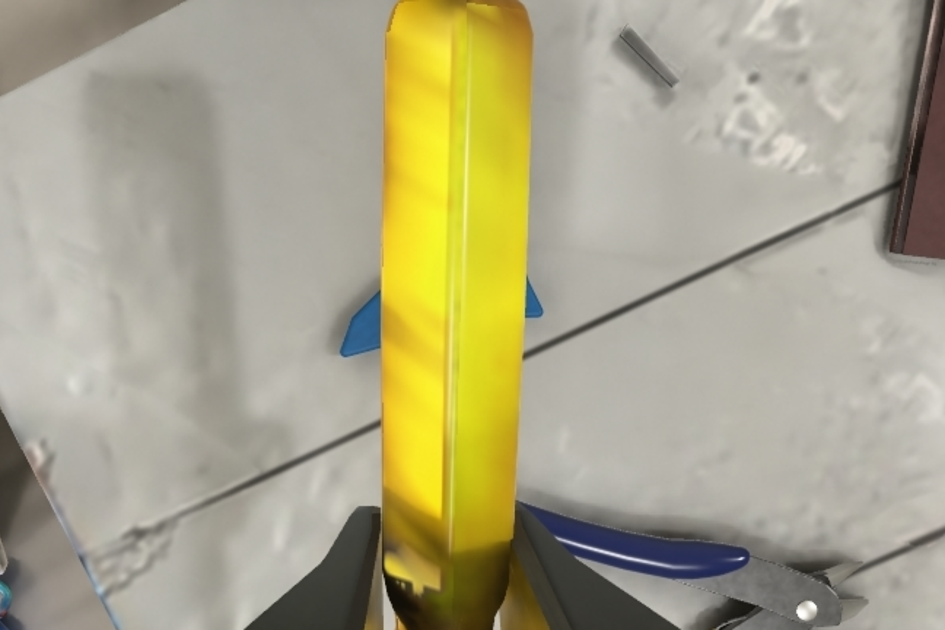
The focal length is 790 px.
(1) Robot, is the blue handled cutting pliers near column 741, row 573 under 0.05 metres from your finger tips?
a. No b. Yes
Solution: a
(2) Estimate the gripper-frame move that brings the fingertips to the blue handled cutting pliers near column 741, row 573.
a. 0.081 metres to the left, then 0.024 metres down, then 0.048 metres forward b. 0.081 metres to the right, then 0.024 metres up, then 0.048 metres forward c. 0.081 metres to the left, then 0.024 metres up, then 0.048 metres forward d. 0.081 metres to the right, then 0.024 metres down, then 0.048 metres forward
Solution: d
